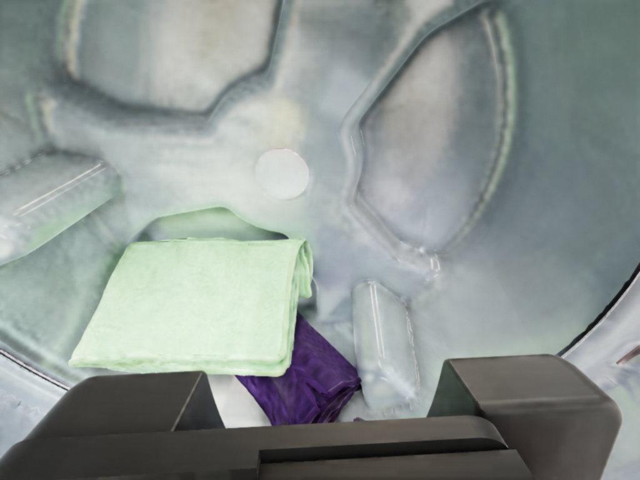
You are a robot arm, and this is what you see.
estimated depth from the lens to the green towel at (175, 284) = 6.5 inches.
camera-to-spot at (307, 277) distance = 6.7 inches.
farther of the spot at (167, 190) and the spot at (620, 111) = The spot at (167, 190).
